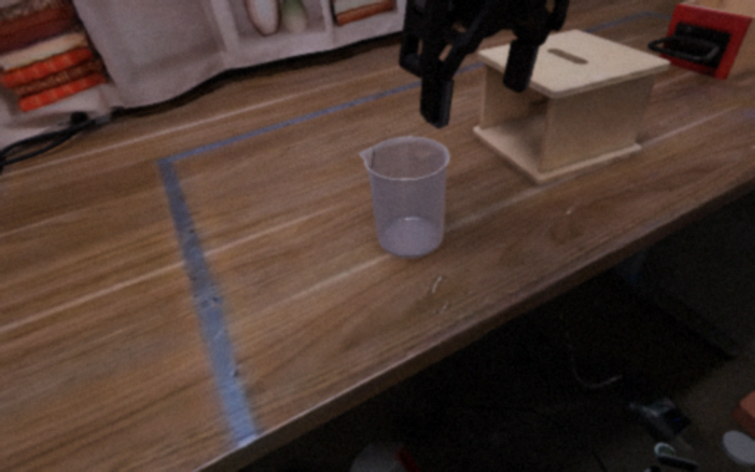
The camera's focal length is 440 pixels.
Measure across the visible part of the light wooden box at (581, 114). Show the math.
Physical span ≈ 19.2 cm
Opposite edges: (482, 82), (636, 133)
Apparent span = √((636 − 482)² + (133 − 82)²) = 162 px
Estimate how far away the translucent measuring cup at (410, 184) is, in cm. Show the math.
Physical span ≈ 11.5 cm
Opposite edges: (401, 137), (425, 254)
Apparent span = √((425 − 401)² + (254 − 137)²) = 119 px
Distance = focal length × physical span ÷ apparent span = 440 × 11.5 ÷ 119 = 42.5 cm
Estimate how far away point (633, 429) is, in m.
1.132
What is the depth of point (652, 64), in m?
0.464
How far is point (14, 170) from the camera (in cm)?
64.1
